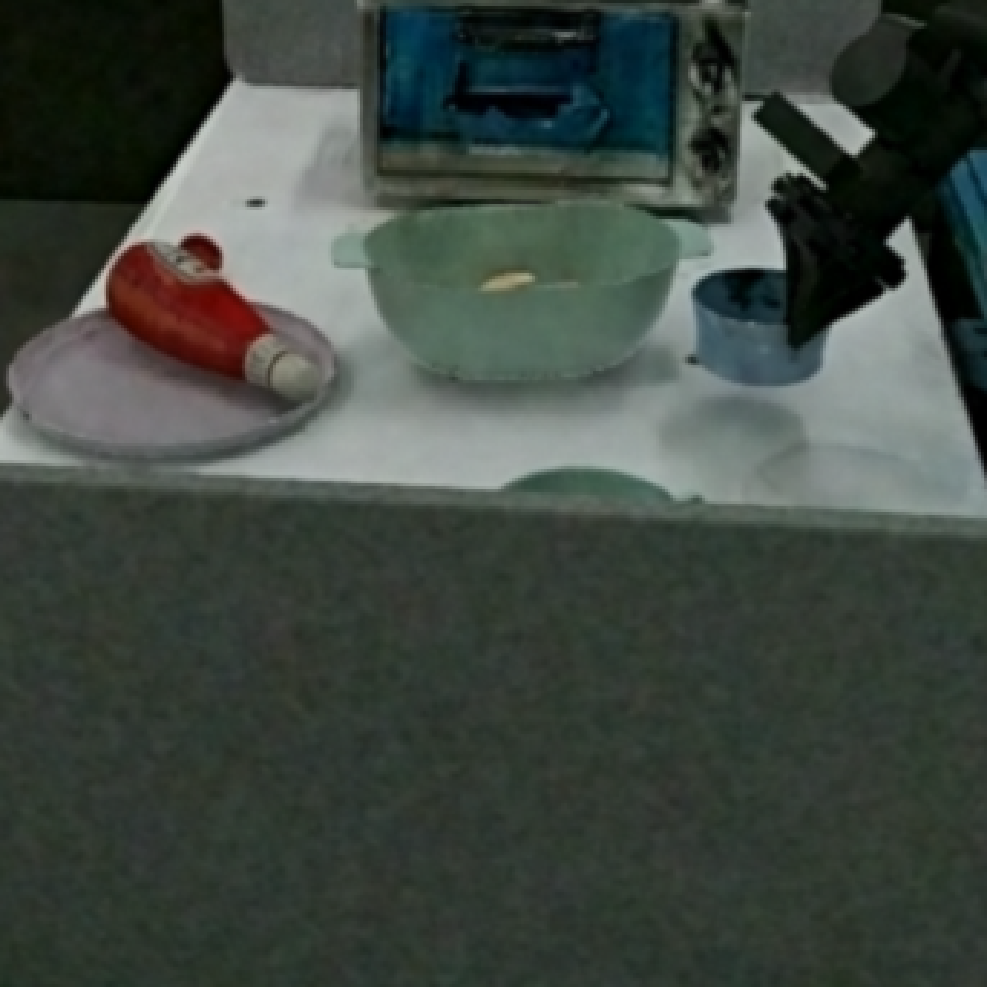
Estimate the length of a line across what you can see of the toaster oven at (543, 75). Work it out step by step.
True size ~ 37.5 cm
Edges: (357, 72), (745, 80)
Size in pixels = sqrt((745 - 357)**2 + (80 - 72)**2) = 388 px
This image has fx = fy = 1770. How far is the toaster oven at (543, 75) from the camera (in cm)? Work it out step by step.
Depth = focal length * true size / size in pixels = 1770 * 37.5 / 388 = 171.1 cm
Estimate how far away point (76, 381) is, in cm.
147.4
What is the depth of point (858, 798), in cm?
72.7
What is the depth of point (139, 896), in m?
0.811
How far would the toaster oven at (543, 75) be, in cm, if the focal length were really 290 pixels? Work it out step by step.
Depth = focal length * true size / size in pixels = 290 * 37.5 / 388 = 28.0 cm
